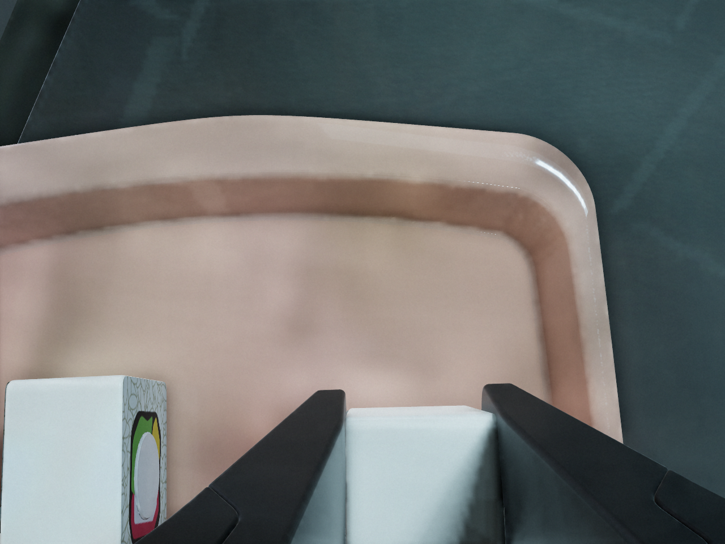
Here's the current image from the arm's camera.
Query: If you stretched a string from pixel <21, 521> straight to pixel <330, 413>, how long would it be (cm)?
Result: 6.4
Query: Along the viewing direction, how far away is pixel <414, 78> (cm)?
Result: 17.5
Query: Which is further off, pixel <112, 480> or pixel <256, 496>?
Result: pixel <112, 480>
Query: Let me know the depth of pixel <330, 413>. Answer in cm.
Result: 9.4
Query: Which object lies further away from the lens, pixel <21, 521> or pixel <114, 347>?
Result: pixel <114, 347>
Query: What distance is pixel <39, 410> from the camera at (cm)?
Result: 12.6
